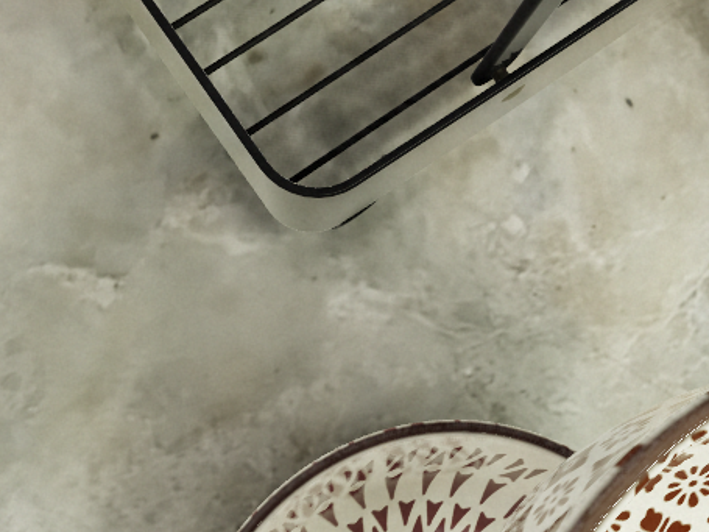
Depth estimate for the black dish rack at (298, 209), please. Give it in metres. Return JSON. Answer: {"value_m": 0.186}
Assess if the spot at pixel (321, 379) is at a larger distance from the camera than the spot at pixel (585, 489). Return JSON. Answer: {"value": true}
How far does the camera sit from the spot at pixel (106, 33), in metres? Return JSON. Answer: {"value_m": 0.244}
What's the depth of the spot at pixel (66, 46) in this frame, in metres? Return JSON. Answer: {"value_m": 0.243}
